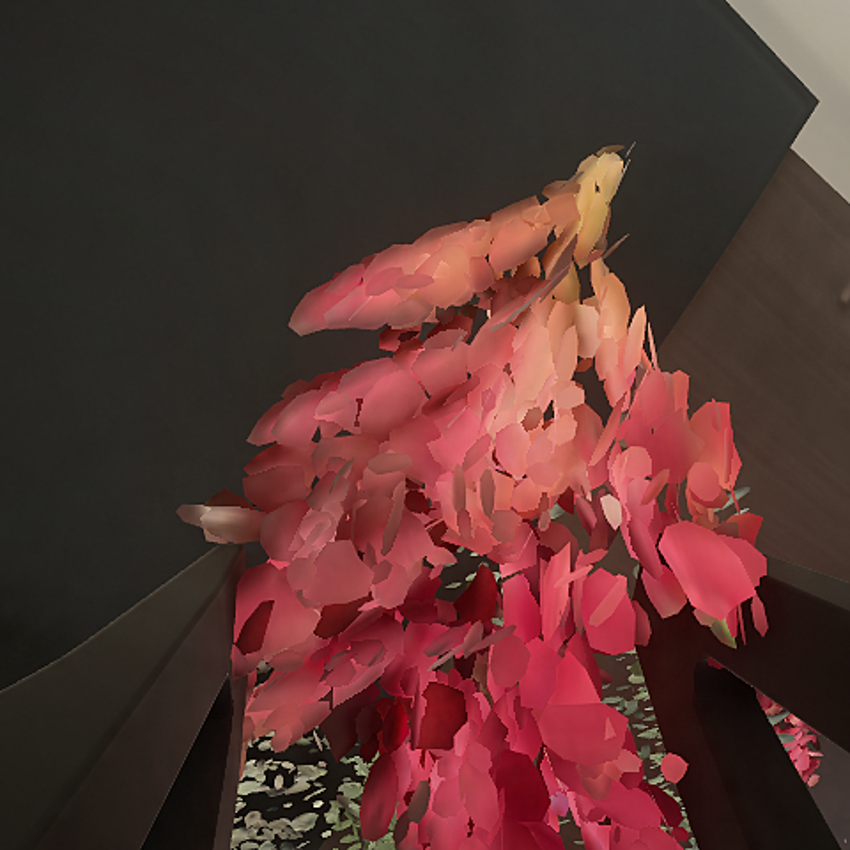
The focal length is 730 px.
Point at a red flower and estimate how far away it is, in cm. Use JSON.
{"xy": [337, 546], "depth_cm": 6.1}
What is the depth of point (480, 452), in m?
0.065
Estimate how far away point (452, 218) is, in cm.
21.1
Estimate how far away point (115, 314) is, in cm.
19.6
